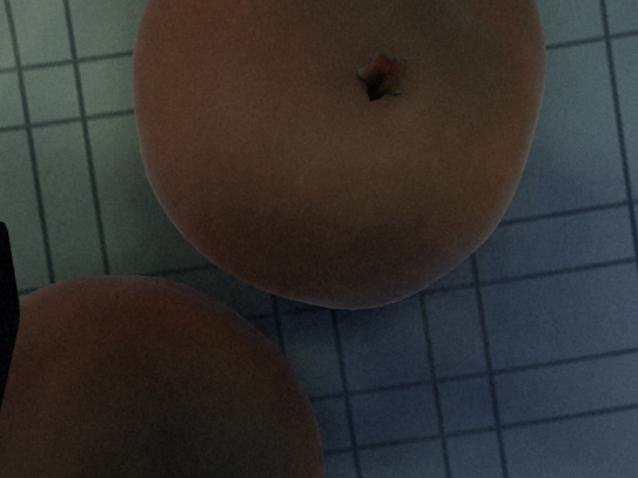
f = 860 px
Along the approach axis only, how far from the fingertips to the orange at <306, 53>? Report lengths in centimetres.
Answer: about 3.3 cm
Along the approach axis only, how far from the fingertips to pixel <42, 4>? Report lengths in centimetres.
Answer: about 9.4 cm
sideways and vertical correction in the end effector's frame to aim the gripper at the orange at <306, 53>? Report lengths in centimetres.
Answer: left 0.6 cm and up 1.7 cm
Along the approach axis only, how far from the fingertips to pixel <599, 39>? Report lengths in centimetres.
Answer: about 9.1 cm
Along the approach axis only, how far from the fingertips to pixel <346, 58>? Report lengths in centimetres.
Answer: about 3.2 cm
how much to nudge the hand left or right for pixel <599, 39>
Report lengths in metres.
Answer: right 0.061 m
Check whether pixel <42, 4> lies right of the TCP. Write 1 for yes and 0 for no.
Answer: 0
